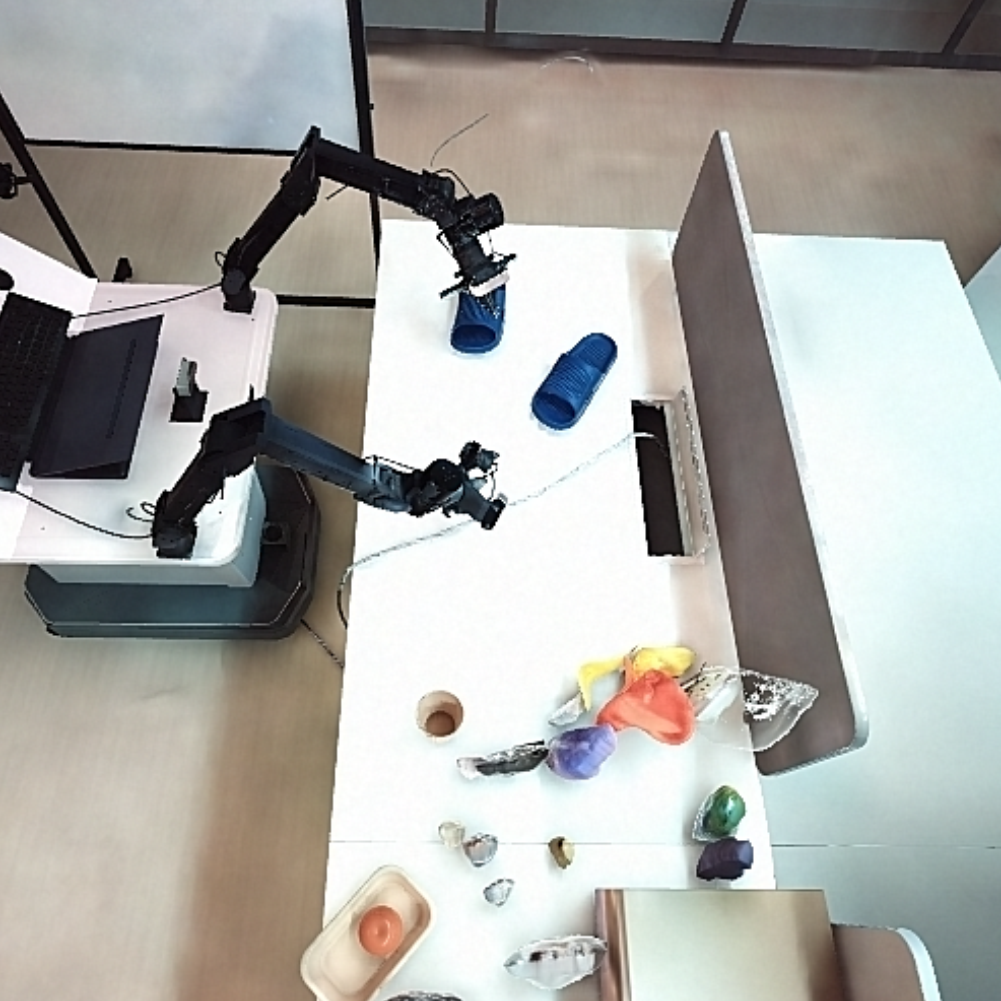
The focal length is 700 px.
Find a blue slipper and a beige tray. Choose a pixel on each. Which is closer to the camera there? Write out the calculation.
Blue slipper: at (581, 378), depth ≈ 143.1 cm
Beige tray: at (344, 983), depth ≈ 101.6 cm
Depths: 101.6 < 143.1
Closer to the camera: beige tray
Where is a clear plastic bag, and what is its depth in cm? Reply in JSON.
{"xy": [758, 719], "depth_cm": 97.6}
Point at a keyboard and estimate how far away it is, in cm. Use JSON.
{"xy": [13, 360], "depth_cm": 137.4}
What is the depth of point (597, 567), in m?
1.325
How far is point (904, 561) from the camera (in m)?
1.358
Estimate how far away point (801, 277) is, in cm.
168.1
